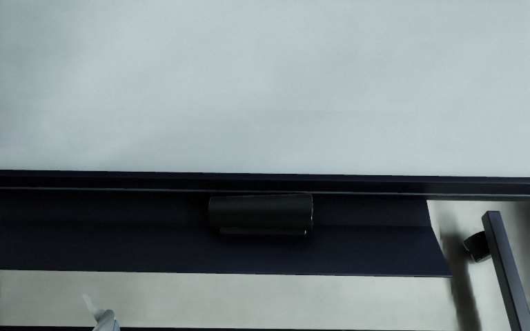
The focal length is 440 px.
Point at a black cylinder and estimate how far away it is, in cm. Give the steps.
Location: (242, 208)
Opposite edges: (208, 215), (312, 215)
Size in pixels = 312 - 208 = 104 px
Real size: about 3.7 cm
Depth = focal length * real size / size in pixels = 440 * 3.7 / 104 = 15.7 cm
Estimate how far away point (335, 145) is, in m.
0.144
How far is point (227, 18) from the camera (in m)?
0.101
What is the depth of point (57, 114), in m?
0.132
